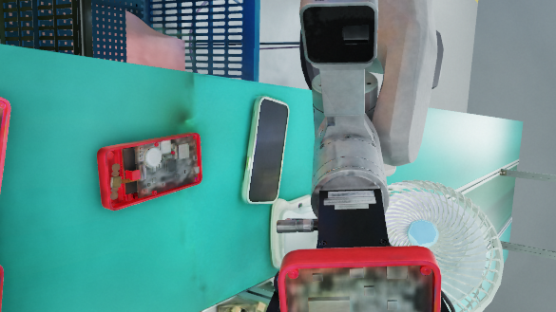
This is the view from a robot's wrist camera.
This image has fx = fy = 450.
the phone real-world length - 6 inches
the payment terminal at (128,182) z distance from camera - 18 inches
